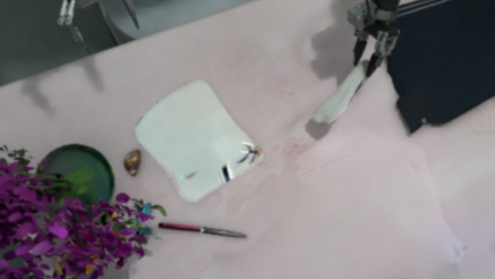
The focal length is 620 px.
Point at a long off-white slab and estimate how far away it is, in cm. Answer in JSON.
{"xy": [326, 110], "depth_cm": 134.6}
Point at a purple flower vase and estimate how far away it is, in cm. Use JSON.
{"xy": [80, 185], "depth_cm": 131.7}
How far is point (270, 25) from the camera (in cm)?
144.6
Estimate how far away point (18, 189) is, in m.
1.092
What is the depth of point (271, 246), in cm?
139.2
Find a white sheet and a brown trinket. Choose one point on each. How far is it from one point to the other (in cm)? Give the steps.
White sheet: pixel (185, 149), depth ~ 140.8 cm
Brown trinket: pixel (135, 160), depth ~ 139.5 cm
Offset across the image ~ 11.5 cm
Depth offset = 140.8 - 139.5 = 1.3 cm
Total distance = sqrt(offset across the image**2 + depth offset**2) = sqrt(11.5**2 + 1.3**2) = 11.6 cm
